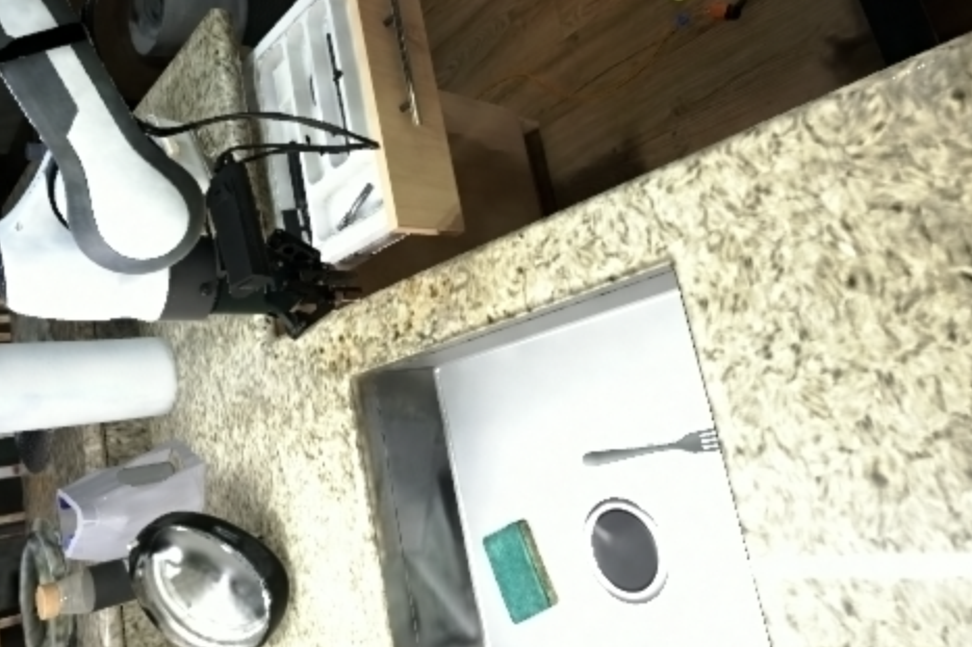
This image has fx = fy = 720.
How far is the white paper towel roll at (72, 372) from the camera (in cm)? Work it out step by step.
Real size: about 13.8 cm
Opposite edges: (71, 341), (75, 424)
Size in pixels = sqrt((75 - 71)^2 + (424 - 341)^2) = 83 px
Distance = focal length * real size / size in pixels = 720 * 13.8 / 83 = 119.7 cm
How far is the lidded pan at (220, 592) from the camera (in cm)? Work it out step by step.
Real size: about 23.0 cm
Opposite edges: (149, 522), (268, 640)
Size in pixels = sqrt((268 - 149)^2 + (640 - 522)^2) = 168 px
Distance = focal length * real size / size in pixels = 720 * 23.0 / 168 = 98.6 cm
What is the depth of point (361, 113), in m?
1.045
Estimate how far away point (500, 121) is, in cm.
166.0
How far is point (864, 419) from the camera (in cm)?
47.8
